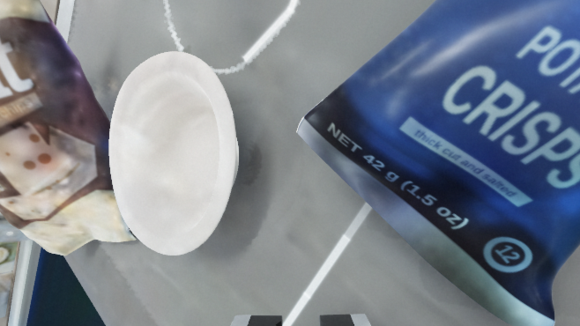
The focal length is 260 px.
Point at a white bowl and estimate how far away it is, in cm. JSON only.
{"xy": [157, 197], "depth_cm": 23.6}
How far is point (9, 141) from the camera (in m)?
0.232
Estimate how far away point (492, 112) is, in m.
0.076
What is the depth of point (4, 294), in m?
0.898
